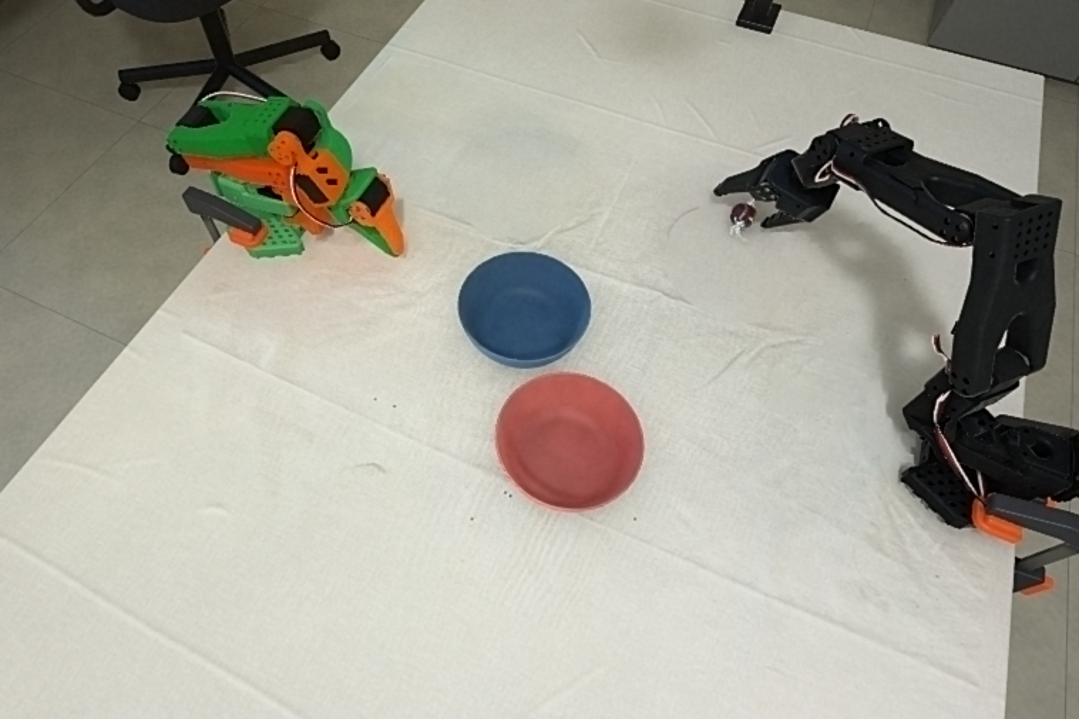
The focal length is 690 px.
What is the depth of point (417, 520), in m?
0.592
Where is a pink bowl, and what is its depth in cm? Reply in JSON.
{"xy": [548, 454], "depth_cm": 62.0}
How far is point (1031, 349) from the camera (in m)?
0.511
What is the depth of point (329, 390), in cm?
65.9
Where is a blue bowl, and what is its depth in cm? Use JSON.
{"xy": [547, 311], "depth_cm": 70.2}
